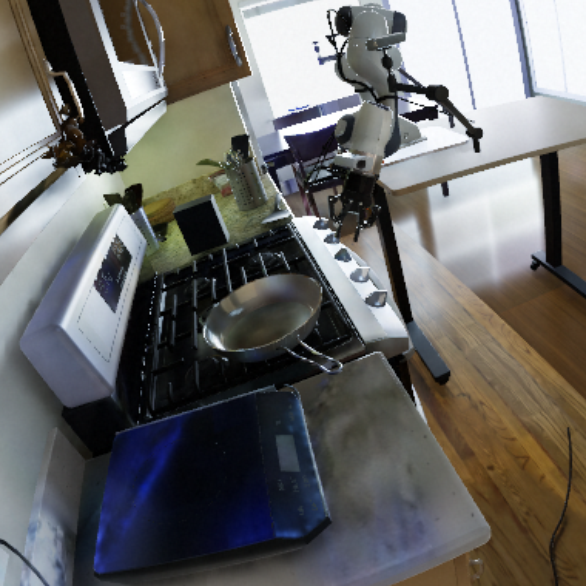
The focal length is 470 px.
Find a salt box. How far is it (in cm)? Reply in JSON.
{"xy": [205, 225], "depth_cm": 149.4}
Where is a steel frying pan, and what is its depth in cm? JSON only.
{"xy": [279, 324], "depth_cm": 99.4}
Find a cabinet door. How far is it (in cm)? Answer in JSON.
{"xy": [13, 124], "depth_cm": 37.4}
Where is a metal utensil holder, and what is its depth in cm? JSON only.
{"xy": [233, 181], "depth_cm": 169.5}
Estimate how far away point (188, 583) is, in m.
0.570
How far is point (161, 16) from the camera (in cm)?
109.3
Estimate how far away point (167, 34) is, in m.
1.127
